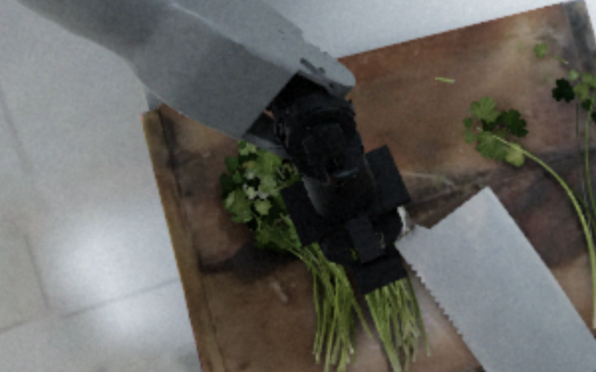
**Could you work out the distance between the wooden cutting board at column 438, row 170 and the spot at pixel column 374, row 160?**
approximately 15 centimeters

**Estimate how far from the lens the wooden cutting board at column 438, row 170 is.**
approximately 347 centimeters

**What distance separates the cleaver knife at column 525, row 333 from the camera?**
approximately 344 centimeters

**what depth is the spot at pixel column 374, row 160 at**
approximately 333 centimeters

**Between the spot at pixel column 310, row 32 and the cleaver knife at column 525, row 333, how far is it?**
approximately 34 centimeters

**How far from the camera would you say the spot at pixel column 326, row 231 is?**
approximately 330 centimeters

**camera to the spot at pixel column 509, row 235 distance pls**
approximately 345 centimeters

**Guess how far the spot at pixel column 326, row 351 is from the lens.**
approximately 345 centimeters

